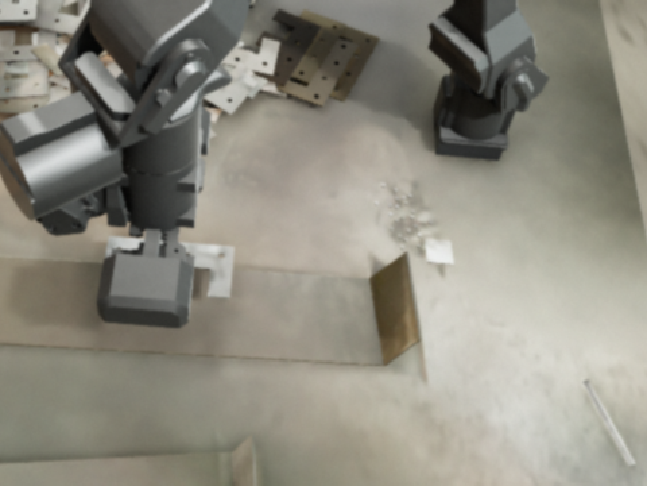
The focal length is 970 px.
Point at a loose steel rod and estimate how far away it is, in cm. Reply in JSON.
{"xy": [607, 417], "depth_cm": 77.0}
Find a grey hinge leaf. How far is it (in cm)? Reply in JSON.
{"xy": [217, 280], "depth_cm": 76.7}
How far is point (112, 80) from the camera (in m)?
0.574
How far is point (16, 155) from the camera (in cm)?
55.5
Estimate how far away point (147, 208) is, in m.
0.658
